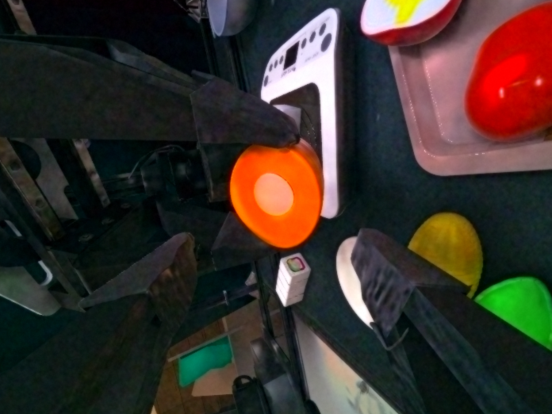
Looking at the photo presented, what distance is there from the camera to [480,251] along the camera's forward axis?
0.133 m

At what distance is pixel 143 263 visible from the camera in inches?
2.36

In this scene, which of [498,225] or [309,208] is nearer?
[309,208]

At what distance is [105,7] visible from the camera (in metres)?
0.504

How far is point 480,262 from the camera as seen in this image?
0.134 metres

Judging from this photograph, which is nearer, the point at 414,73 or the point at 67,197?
the point at 414,73

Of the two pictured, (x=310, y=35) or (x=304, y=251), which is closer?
(x=310, y=35)

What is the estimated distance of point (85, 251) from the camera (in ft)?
0.279

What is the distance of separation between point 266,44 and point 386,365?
1.449 ft

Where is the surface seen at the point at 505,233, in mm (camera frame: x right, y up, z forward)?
(132, -15, 136)

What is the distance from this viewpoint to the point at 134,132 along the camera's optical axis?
2.26 inches

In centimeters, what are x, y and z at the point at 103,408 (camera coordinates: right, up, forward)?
(-3.8, -4.4, 5.0)

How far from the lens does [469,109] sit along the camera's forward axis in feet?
0.380

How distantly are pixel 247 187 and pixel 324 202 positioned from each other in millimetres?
161

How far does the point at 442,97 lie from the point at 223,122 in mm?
154

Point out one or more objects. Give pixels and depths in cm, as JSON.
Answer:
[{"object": "white block", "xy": [294, 269], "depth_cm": 35.7}]

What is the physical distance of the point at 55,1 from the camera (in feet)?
1.539

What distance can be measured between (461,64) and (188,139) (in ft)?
0.532
